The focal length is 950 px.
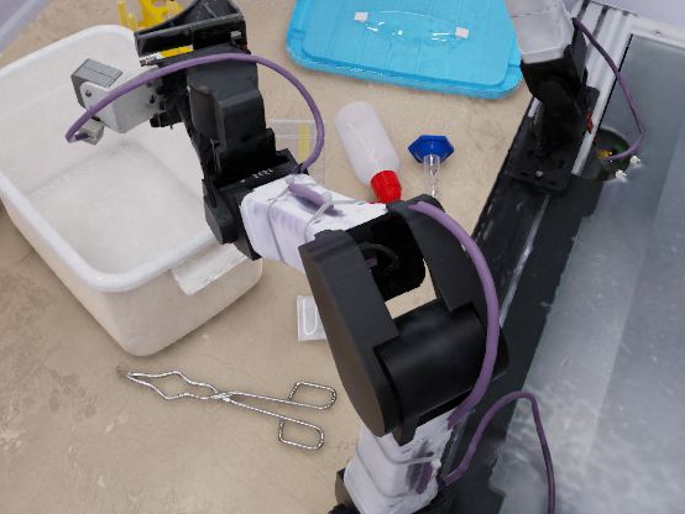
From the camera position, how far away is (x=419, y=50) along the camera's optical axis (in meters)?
1.33

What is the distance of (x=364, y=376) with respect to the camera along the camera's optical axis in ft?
1.83

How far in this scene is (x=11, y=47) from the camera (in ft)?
4.34

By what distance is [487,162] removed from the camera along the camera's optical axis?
1222mm

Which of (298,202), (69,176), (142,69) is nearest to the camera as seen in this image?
(298,202)

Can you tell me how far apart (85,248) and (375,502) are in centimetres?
53.6

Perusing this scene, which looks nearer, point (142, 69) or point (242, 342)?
point (142, 69)

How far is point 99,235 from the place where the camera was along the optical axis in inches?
44.42

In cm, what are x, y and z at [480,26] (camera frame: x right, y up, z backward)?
(19.9, 33.4, -136.3)

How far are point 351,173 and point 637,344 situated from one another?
15.93 inches

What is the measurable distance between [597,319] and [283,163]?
45.5 centimetres

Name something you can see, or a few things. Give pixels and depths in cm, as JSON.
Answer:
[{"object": "white wash bottle", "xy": [371, 145], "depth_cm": 115.6}, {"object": "clear graduated cylinder", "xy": [434, 152], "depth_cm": 118.0}, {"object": "blue tray", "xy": [334, 29], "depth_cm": 134.9}]

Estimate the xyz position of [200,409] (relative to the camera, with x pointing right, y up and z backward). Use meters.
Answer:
(-0.149, -0.160, -1.003)

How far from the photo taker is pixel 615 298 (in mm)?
1092

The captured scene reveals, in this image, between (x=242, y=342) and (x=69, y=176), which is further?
(x=69, y=176)

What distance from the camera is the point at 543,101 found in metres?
1.13

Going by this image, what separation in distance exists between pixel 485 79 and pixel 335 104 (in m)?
0.21

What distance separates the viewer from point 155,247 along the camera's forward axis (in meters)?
1.12
